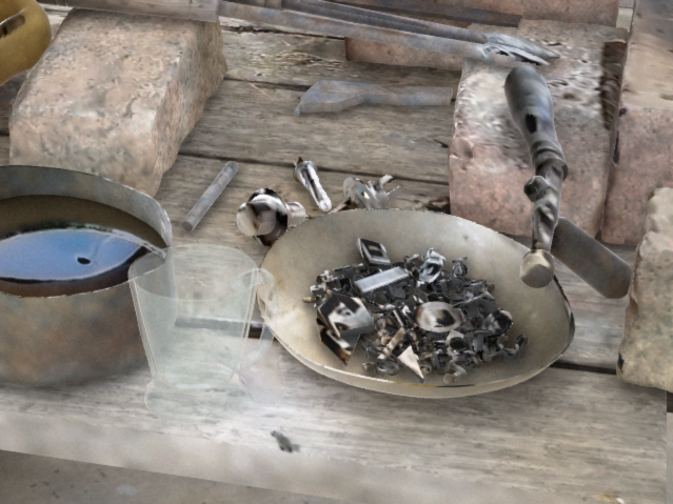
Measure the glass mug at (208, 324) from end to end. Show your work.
True size ≈ 10.5 cm
Opposite edges: (198, 243), (221, 420)
Apparent size = sqrt((221 - 198)^2 + (420 - 243)^2) = 178 px
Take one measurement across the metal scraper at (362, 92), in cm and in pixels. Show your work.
True size ≈ 11.6 cm
Opposite edges: (301, 97), (452, 87)
Apparent size = sqrt((452 - 301)^2 + (97 - 87)^2) = 151 px
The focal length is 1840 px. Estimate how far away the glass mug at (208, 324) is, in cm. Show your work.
Distance = focal length * true size / apparent size = 1840 * 10.5 / 178 = 108.5 cm
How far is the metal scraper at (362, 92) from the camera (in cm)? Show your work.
Distance = focal length * true size / apparent size = 1840 * 11.6 / 151 = 141.4 cm
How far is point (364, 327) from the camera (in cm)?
114.3
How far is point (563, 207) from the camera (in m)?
1.236
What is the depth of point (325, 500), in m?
2.193
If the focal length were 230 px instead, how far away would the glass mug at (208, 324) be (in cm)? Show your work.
Distance = focal length * true size / apparent size = 230 * 10.5 / 178 = 13.6 cm
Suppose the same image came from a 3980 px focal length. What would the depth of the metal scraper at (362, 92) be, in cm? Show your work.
Distance = focal length * true size / apparent size = 3980 * 11.6 / 151 = 305.7 cm
